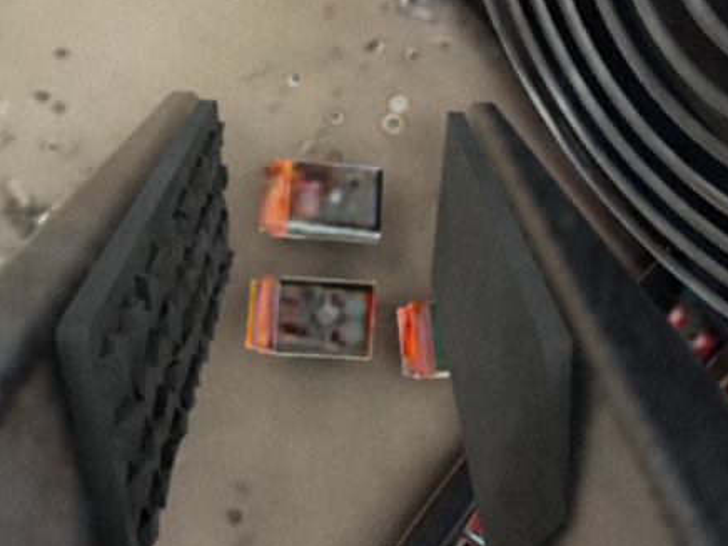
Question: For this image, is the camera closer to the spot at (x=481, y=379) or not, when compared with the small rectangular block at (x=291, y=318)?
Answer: Yes.

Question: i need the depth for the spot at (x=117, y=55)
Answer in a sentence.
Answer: It's 0.118 m away.

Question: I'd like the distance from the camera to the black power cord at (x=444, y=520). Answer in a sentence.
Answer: Its depth is about 0.099 m.

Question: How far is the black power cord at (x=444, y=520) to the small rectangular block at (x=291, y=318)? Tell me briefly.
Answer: Roughly 0.038 m.

